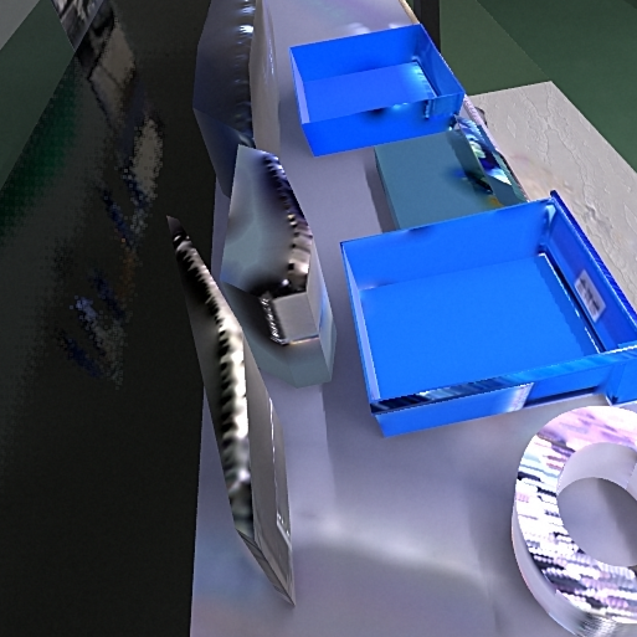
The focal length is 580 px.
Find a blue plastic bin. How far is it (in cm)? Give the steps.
Location: (553, 320)
Opposite edges: (357, 341), (623, 291)
Apparent size = sqrt((623 - 357)^2 + (341 - 291)^2) = 271 px
Physical size: about 25.5 cm
Depth = focal length * physical size / apparent size = 580 * 25.5 / 271 = 54.6 cm
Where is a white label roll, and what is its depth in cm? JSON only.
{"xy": [546, 559], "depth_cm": 39.0}
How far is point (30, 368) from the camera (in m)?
1.18
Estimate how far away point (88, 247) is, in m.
1.45
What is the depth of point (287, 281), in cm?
50.3
